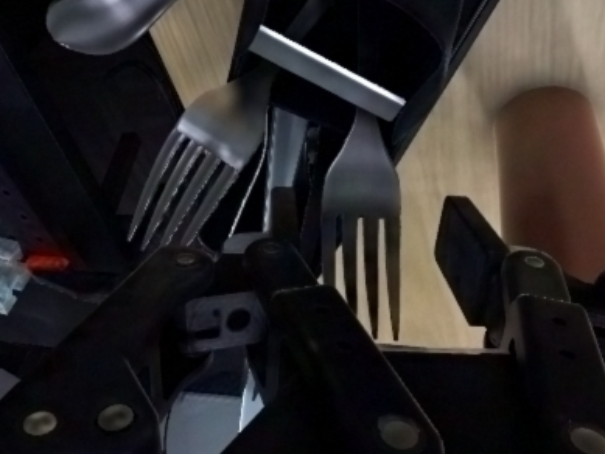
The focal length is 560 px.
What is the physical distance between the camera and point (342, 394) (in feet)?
0.262

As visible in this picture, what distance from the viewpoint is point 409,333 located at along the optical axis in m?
0.479

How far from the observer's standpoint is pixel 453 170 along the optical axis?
33.7 cm

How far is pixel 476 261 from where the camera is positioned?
0.143 meters

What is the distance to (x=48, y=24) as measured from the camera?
0.123 metres

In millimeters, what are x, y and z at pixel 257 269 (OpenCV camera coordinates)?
(-10, 9, 116)

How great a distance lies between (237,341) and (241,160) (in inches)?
2.53

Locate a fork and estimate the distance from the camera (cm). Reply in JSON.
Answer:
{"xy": [355, 174], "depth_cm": 18.1}

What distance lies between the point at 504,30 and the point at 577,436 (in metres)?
0.232

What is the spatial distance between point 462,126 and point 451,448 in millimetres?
255

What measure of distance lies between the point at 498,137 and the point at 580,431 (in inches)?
9.17

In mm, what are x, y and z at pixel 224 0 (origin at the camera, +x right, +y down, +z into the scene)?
(-40, -115, 279)

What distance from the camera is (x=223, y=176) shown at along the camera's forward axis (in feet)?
0.560

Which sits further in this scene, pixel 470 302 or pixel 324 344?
pixel 470 302

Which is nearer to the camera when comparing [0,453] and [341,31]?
[0,453]

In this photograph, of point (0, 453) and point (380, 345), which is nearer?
point (0, 453)

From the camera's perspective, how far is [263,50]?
162 millimetres

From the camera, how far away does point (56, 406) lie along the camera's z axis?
0.078 m
